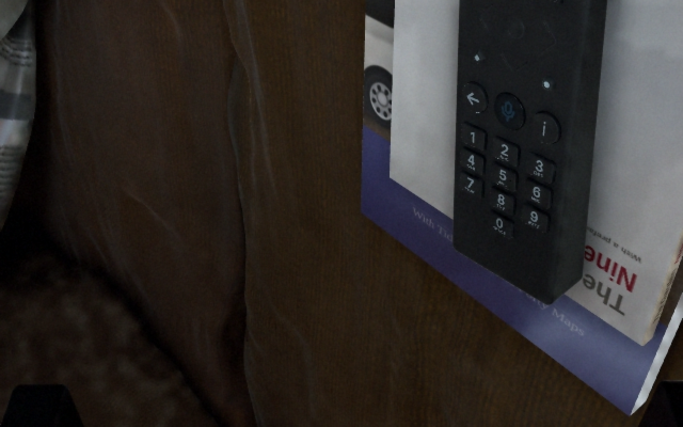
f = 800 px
Align with the dark remote: left or right?
=> right
Which is nearer the fingertip pads, pixel (253,47) or pixel (616,126)?
=> pixel (616,126)
Which way, and how far, should the hand shift sideways to be centered on pixel (571,37), in inches?
=> 2.3 right
How far does the arm still need to advance before the fingertips are even with the dark remote, in inches? Number only.
=> 4.5
Report the distance pixel (571,37) lies ahead of the fingertips along the gripper's heading. Answer in inches. Number only.
=> 4.2
